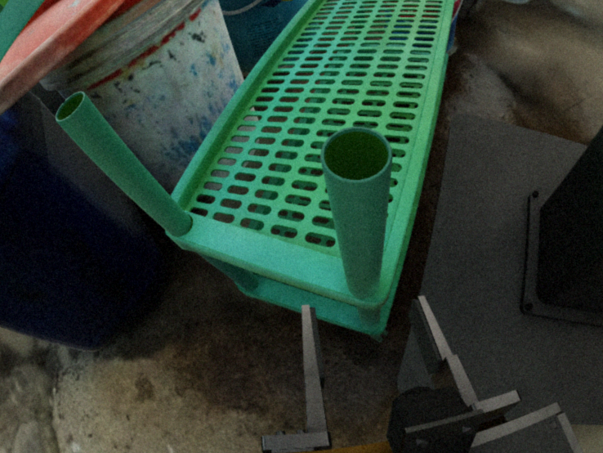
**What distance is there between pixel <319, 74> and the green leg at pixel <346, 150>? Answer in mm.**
306 mm

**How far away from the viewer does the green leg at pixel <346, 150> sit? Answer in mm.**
120 mm

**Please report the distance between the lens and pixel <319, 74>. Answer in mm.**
383 mm

